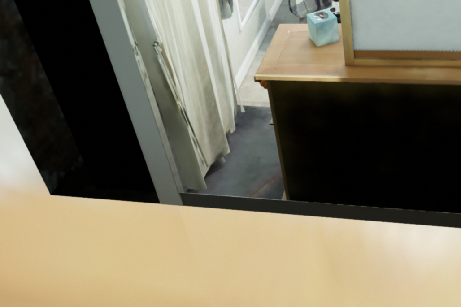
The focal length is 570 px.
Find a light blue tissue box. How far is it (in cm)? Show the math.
Position in the image: (318, 23)
Edges: (318, 11), (327, 43)
Span in the image = √((327 - 318)² + (43 - 11)²) = 33 px
Real span ≈ 16.3 cm
Distance from the camera = focal length × real span / span in the image = 570 × 16.3 / 33 = 281.5 cm
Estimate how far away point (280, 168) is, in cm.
331.9
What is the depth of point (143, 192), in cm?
329.9
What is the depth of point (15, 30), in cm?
306.1
